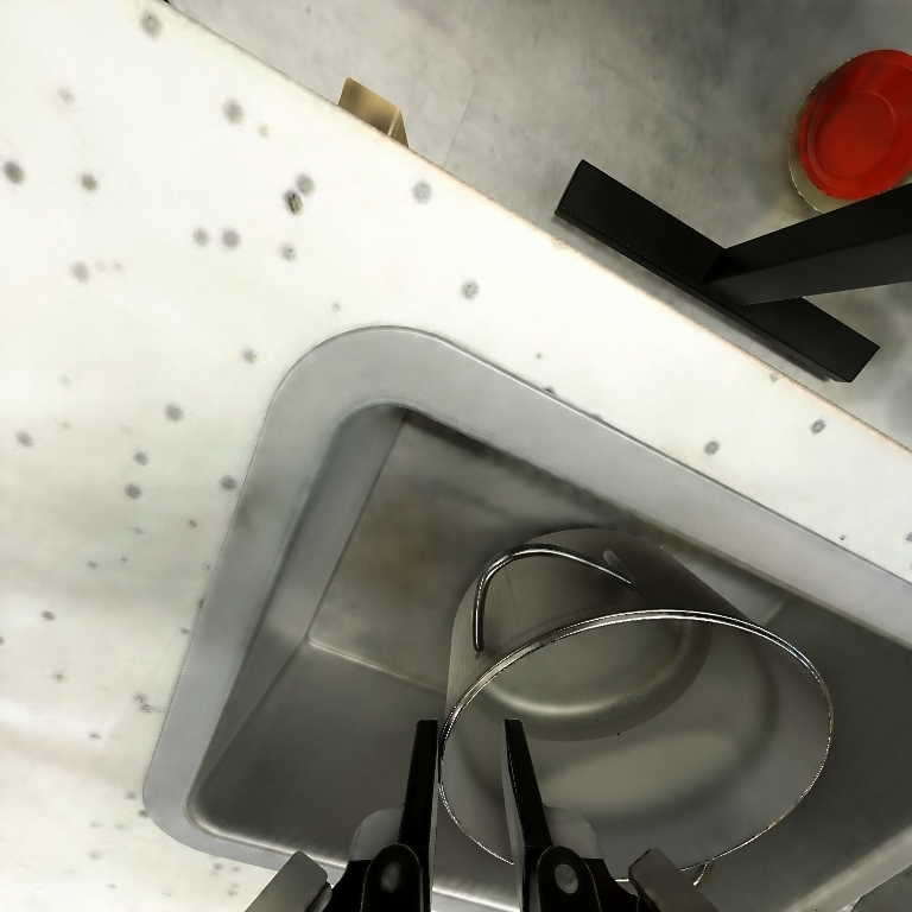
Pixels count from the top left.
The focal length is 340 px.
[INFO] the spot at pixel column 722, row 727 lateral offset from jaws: Right 10.9 cm.
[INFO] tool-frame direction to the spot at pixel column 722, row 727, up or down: Down.
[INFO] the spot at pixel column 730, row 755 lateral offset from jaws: Right 10.8 cm.
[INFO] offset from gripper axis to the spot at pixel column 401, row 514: Left 2.9 cm; up 6.9 cm.
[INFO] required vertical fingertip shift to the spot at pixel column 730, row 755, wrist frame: Down 2.6 cm.
